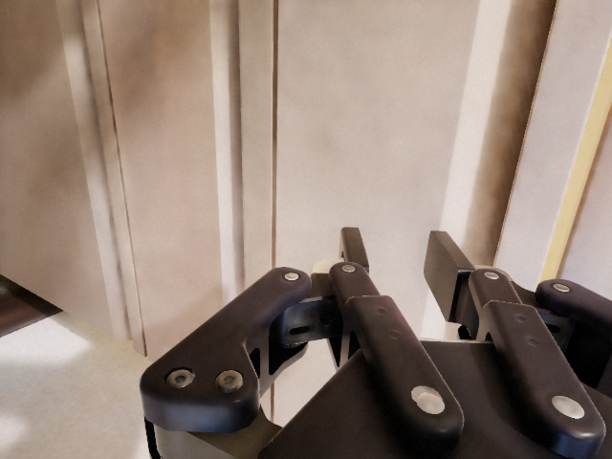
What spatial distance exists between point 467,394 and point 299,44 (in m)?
0.17

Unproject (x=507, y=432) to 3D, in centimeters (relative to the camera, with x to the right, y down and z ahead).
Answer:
(3.6, 3.7, 7.2)

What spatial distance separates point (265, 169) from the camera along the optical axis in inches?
9.13

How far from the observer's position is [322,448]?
0.07 metres

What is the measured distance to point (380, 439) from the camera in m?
0.07

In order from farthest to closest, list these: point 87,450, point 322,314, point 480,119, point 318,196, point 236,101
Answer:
1. point 87,450
2. point 236,101
3. point 318,196
4. point 480,119
5. point 322,314

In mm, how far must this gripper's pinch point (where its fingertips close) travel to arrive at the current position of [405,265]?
36

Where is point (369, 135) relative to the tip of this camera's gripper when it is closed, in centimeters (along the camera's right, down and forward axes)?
(-0.6, -5.4, 2.1)

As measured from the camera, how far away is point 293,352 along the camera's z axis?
12.1 centimetres

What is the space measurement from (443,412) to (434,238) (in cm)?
10.0

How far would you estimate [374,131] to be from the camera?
0.19m

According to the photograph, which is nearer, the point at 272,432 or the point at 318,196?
the point at 272,432

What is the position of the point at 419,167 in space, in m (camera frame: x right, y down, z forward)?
(0.052, -0.028, 0.183)

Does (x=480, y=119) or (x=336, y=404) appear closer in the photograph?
(x=336, y=404)

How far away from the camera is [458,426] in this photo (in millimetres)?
66

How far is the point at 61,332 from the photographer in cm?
54.1

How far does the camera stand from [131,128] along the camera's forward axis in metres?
0.28

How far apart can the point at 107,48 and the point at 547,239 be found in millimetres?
289

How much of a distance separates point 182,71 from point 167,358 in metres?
0.21

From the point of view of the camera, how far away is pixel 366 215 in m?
0.20

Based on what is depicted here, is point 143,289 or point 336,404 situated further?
point 143,289

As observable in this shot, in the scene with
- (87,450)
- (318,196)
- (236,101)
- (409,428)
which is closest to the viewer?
(409,428)

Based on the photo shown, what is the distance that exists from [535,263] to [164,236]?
244mm

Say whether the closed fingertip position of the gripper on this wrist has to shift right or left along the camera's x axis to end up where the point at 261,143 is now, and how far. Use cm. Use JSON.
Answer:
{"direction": "left", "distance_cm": 6.2}

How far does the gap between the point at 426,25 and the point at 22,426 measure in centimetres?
49.3

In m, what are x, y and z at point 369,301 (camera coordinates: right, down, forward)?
(0.016, 0.018, 0.099)

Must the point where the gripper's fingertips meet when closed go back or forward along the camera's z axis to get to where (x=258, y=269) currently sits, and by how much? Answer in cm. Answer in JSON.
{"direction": "forward", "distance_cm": 8.9}
